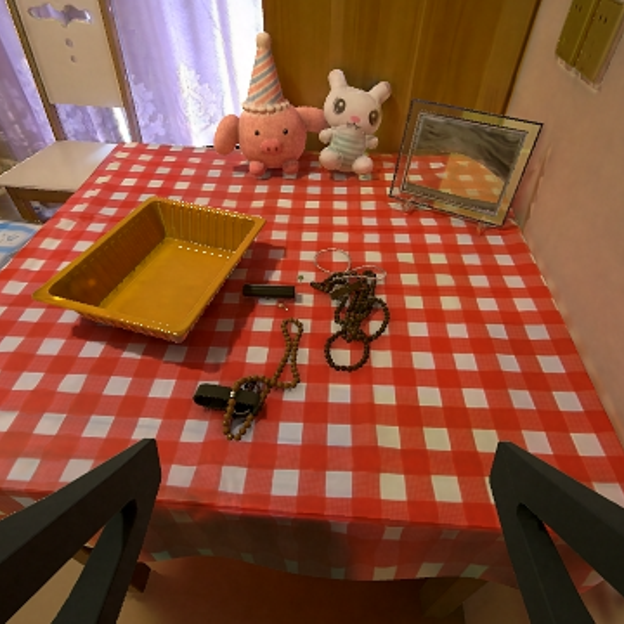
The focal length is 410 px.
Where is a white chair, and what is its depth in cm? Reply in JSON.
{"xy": [89, 59], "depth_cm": 147.0}
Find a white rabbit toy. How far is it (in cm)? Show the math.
Pixel: (347, 143)
Edges: (324, 117), (376, 129)
Size in pixels = √((376 - 324)² + (129 - 117)²) = 53 px
Actual size ≈ 10.6 cm
Depth = focal length × actual size / size in pixels = 410 × 10.6 / 53 = 82.0 cm
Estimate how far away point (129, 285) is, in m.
0.599
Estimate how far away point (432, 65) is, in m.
0.788
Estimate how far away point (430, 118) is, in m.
0.686
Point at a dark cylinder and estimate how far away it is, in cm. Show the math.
Pixel: (283, 290)
Edges: (243, 291), (295, 291)
Size in pixels = 295 - 243 = 52 px
Actual size ≈ 7.5 cm
Depth = focal length × actual size / size in pixels = 410 × 7.5 / 52 = 59.1 cm
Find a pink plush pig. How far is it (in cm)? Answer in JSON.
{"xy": [278, 139], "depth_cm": 78.3}
